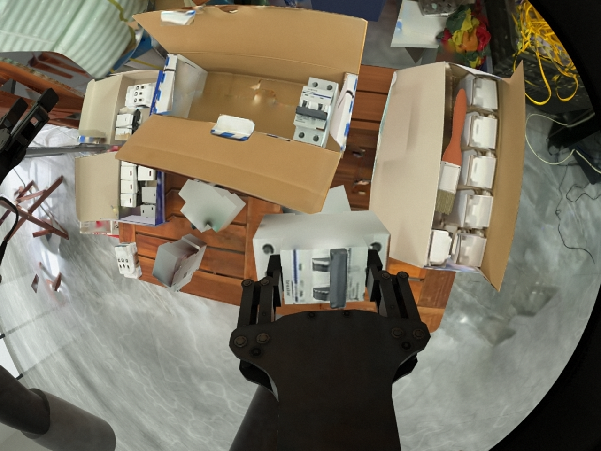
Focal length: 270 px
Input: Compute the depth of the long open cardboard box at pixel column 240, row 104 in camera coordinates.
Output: 40.1 cm
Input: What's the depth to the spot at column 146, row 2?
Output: 47.4 cm
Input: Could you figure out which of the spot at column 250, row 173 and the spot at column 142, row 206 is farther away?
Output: The spot at column 142, row 206
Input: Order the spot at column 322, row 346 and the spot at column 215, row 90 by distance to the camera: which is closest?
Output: The spot at column 322, row 346
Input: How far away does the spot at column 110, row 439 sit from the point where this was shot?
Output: 27.3 cm
